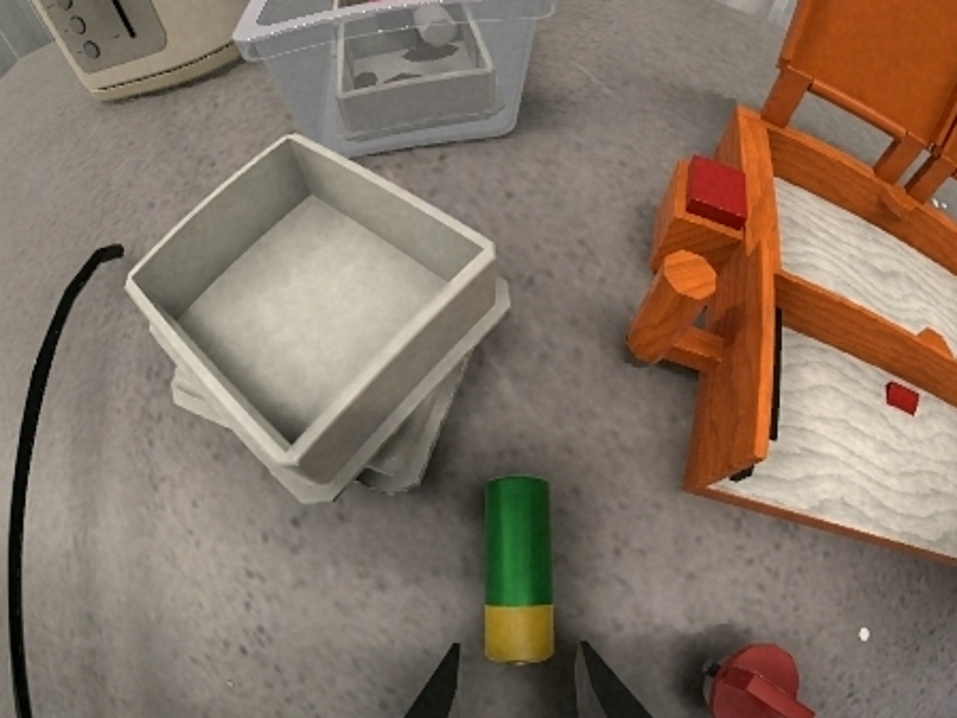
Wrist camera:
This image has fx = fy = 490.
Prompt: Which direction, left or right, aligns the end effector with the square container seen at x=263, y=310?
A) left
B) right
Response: A

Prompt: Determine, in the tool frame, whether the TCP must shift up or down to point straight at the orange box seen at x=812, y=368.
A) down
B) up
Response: B

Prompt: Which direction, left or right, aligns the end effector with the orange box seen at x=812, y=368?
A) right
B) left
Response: A

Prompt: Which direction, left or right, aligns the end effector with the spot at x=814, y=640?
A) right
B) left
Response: A

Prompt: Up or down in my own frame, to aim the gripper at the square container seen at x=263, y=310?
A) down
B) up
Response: B

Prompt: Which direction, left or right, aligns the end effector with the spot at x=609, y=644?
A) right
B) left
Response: A

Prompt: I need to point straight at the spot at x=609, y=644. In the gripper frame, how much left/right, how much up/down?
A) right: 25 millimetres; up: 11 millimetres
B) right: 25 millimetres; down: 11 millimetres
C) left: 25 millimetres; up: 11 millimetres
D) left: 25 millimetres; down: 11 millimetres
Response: B

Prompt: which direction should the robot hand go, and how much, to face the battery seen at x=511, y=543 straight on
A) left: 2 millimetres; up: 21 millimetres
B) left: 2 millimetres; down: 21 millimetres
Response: A

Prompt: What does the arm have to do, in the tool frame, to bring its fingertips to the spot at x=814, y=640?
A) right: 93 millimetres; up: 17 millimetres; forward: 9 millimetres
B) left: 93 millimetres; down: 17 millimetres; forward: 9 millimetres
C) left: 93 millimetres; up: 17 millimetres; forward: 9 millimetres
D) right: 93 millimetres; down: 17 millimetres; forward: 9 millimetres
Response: D

